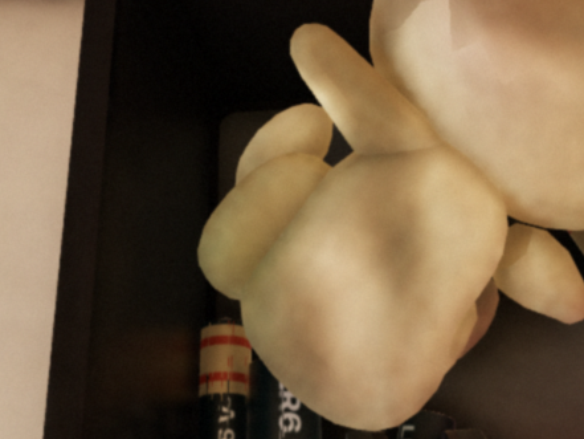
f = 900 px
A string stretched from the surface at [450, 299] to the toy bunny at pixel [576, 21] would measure 44mm.
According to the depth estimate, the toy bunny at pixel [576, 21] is 128mm from the camera.
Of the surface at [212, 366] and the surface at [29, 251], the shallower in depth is the surface at [212, 366].
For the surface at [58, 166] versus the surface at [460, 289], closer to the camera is the surface at [460, 289].
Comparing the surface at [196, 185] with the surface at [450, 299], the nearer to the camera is the surface at [450, 299].
